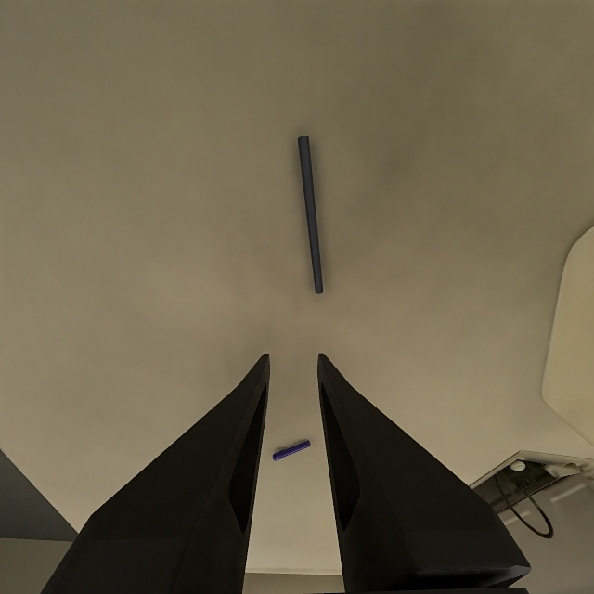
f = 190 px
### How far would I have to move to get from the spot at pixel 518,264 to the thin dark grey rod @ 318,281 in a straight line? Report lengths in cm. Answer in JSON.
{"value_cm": 13}

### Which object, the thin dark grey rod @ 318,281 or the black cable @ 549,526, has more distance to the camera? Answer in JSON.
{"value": "black cable"}

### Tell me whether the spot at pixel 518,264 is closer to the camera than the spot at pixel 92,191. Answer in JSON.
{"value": false}

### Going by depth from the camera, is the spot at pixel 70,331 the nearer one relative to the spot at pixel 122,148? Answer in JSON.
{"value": false}

